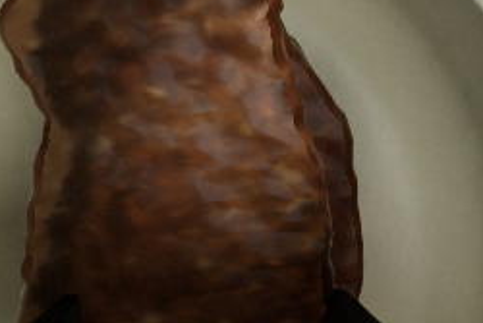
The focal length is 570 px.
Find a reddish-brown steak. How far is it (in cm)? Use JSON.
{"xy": [147, 167], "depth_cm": 10.1}
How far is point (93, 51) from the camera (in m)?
0.094
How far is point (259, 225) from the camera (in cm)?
10.3
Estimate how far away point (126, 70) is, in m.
0.095
